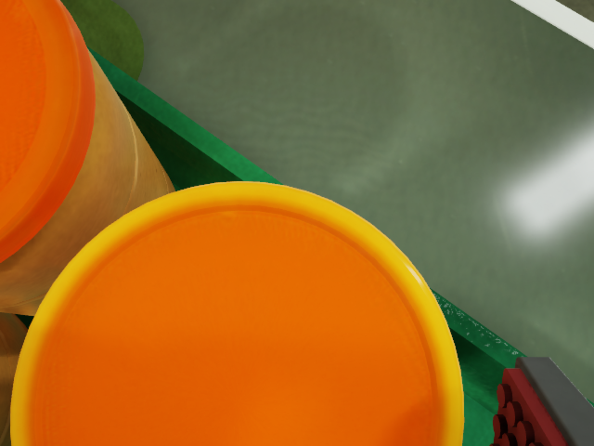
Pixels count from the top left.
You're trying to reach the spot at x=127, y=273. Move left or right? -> left
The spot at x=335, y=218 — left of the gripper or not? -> Nope
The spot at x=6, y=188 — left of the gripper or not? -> Yep
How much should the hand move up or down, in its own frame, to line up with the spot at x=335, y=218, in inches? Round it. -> up by 1
